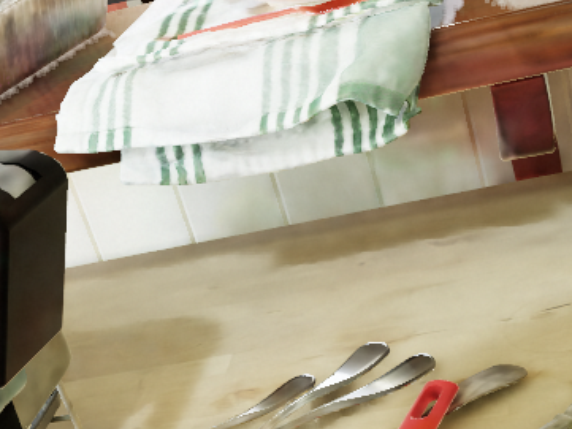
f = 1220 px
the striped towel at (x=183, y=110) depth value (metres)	0.77
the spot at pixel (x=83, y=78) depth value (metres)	0.83
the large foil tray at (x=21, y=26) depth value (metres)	0.88
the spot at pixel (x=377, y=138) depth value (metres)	0.74
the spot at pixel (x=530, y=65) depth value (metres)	0.73
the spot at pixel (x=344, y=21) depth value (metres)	0.80
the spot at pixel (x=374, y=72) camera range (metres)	0.71
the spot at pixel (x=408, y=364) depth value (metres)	0.70
